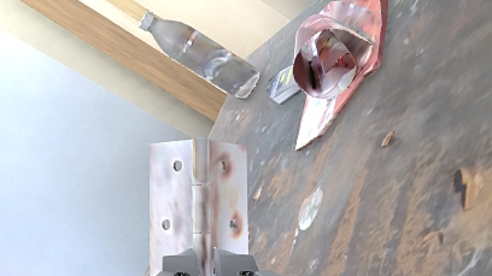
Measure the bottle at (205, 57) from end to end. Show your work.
Actual size ≈ 20.8 cm
Endpoints: (150, 23), (254, 88)
Apparent size = sqrt((254 - 150)^2 + (88 - 23)^2) = 123 px
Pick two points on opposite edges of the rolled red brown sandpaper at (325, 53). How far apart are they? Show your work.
Actual size ≈ 8.7 cm
Endpoints: (306, 93), (341, 23)
Apparent size = sqrt((341 - 306)^2 + (93 - 23)^2) = 78 px
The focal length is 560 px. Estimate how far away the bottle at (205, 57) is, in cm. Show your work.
Distance from the camera = focal length * actual size / apparent size = 560 * 20.8 / 123 = 94.7 cm
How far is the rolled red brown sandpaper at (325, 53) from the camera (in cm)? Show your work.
Distance from the camera = focal length * actual size / apparent size = 560 * 8.7 / 78 = 62.5 cm
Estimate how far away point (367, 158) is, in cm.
51.4
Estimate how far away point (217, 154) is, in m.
0.241
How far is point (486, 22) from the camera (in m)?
0.450
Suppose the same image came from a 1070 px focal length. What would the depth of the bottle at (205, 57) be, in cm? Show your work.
Distance from the camera = focal length * actual size / apparent size = 1070 * 20.8 / 123 = 180.9 cm
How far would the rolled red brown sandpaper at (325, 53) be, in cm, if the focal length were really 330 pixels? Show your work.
Distance from the camera = focal length * actual size / apparent size = 330 * 8.7 / 78 = 36.8 cm
